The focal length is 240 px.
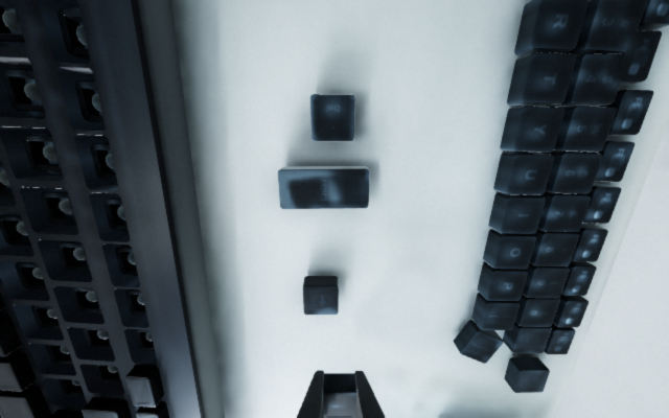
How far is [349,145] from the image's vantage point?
0.323 feet

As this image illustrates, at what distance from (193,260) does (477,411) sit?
0.178 meters

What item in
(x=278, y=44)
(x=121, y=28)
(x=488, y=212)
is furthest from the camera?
(x=488, y=212)

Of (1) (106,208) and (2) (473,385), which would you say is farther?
(2) (473,385)

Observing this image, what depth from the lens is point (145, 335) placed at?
4.14 inches

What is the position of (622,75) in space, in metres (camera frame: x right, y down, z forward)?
(0.099, -0.046, 0.084)

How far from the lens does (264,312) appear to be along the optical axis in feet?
0.398

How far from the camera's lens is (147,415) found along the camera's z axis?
104mm

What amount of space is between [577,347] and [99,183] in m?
0.232

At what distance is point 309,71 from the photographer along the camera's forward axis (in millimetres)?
90

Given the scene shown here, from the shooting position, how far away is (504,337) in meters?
0.125

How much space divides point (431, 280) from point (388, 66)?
9.5 cm

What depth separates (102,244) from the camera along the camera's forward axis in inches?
3.39

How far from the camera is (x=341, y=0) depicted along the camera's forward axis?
0.084 metres

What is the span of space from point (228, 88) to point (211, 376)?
0.132 meters

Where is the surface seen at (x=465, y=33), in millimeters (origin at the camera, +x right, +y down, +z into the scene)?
(47, -63, 88)

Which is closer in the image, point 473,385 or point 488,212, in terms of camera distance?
point 488,212

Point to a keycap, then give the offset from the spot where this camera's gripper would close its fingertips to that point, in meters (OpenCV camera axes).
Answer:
(579, 167), offset (0.092, -0.086, -0.006)
